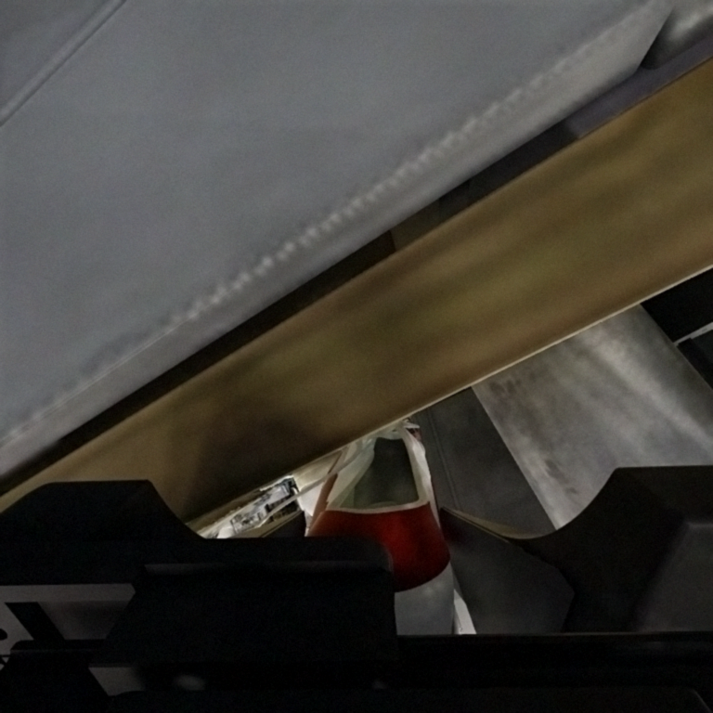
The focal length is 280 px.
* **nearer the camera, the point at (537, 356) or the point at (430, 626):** The point at (430, 626).
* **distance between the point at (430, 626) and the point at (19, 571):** 9 cm.
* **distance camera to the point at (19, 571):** 3 cm.
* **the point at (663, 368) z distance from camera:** 13 cm.
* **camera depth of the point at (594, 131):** 6 cm.
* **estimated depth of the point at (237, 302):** 8 cm.
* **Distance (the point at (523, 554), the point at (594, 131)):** 10 cm.
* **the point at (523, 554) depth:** 7 cm.
